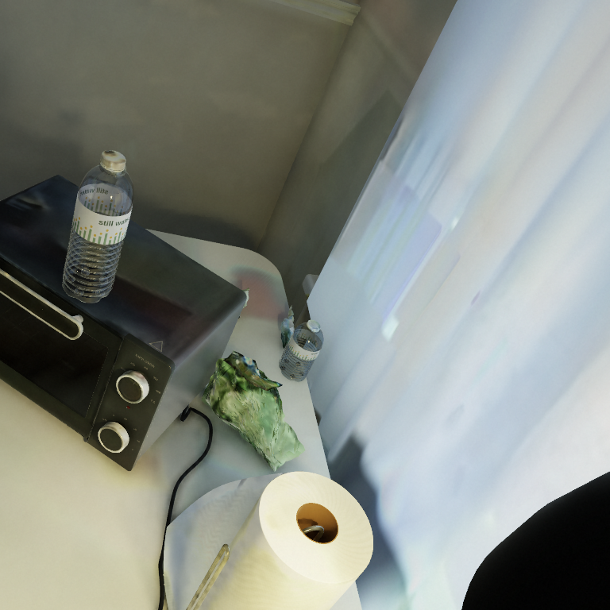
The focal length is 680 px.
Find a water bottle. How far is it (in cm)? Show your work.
Position in the image: (112, 202)
Edges: (71, 228), (124, 239)
Size in pixels = √((124 - 71)² + (239 - 228)²) = 54 px
Actual size ≈ 6.2 cm
Distance from the camera = focal length × actual size / size in pixels = 680 × 6.2 / 54 = 78.1 cm
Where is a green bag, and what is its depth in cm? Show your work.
Position in the image: (234, 391)
Edges: (215, 366), (303, 452)
Size in pixels = √((303 - 215)² + (452 - 366)²) = 123 px
Actual size ≈ 18.3 cm
Distance from the camera = focal length × actual size / size in pixels = 680 × 18.3 / 123 = 101.2 cm
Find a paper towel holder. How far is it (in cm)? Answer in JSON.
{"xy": [204, 581], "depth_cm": 67.5}
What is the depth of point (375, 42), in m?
1.45
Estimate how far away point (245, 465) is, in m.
1.01
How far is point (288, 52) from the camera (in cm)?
160.2
